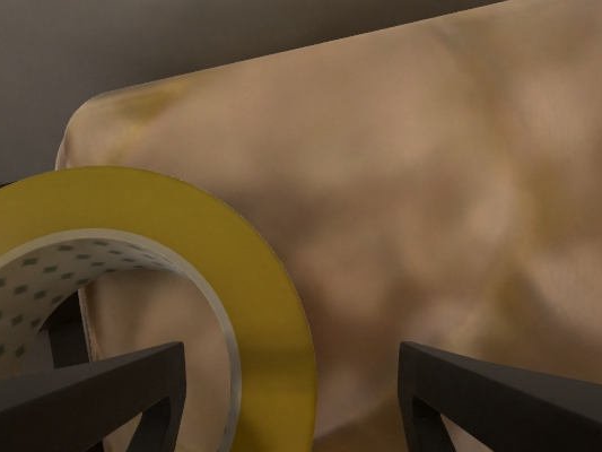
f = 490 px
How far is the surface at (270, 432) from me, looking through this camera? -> Maybe 11.5 centimetres.
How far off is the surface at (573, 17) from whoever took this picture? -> About 20.1 centimetres from the camera.
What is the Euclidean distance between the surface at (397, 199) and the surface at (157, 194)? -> approx 8.7 centimetres
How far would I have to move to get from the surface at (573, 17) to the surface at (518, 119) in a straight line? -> My estimate is 5.4 centimetres.
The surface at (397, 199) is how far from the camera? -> Looks like 17.8 centimetres.
